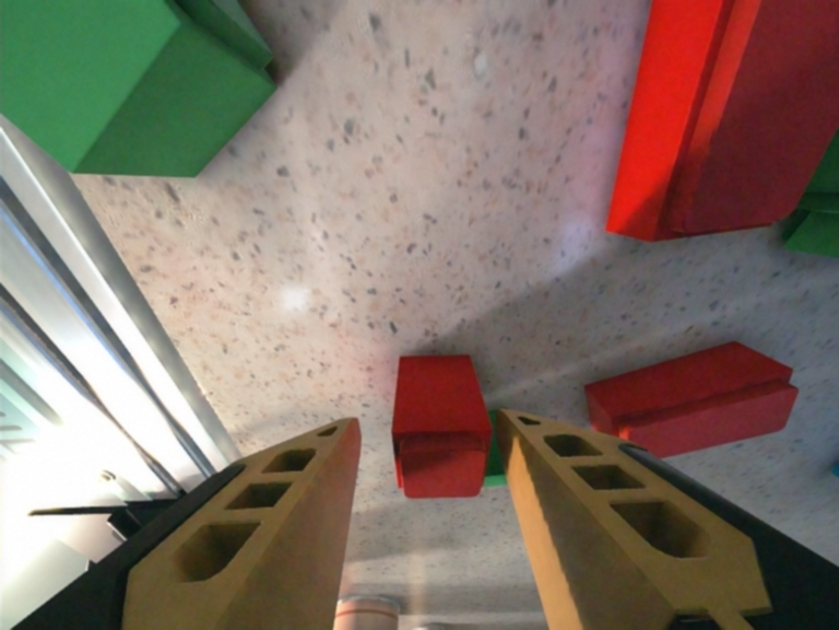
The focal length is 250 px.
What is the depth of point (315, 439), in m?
0.072
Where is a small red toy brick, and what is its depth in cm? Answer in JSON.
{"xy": [430, 405], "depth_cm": 8.5}
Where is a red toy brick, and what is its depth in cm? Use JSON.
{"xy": [745, 398], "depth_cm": 9.1}
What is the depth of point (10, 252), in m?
0.090
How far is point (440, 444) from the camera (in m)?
0.075
